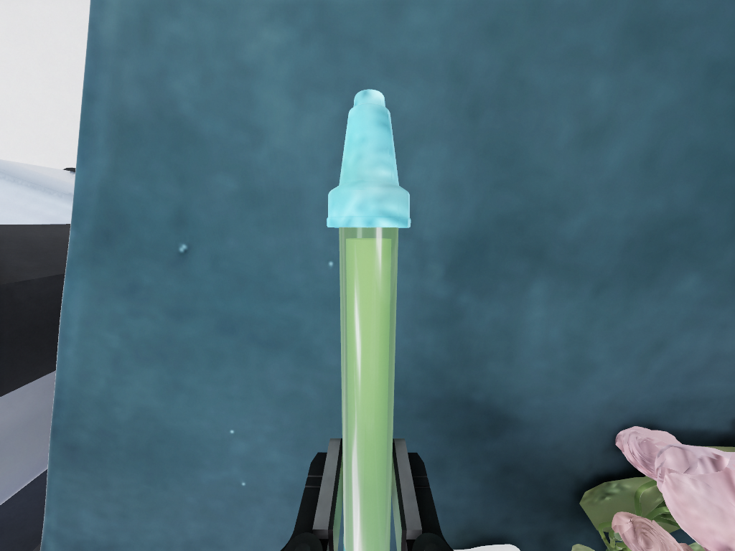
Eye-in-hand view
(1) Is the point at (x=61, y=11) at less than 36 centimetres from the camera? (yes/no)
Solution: no
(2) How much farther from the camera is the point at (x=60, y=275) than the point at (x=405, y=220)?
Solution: 19.8 centimetres
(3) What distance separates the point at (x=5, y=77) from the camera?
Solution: 80.8 centimetres
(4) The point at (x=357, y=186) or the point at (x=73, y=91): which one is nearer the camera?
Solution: the point at (x=357, y=186)
